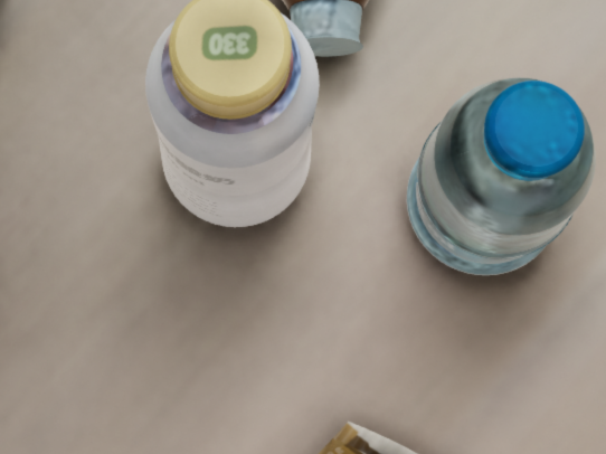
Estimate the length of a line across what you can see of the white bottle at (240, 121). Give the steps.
Real size ~ 5.9 cm
Edges: (155, 127), (314, 116)
Apparent size = sqrt((314 - 155)**2 + (127 - 116)**2) = 159 px
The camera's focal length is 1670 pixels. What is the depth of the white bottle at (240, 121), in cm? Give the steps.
Depth = focal length * real size / apparent size = 1670 * 5.9 / 159 = 62.0 cm
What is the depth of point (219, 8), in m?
0.57
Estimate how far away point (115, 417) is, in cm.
75.0
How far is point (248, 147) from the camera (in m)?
0.61
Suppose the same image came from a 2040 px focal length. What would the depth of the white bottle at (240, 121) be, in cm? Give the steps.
Depth = focal length * real size / apparent size = 2040 * 5.9 / 159 = 75.7 cm
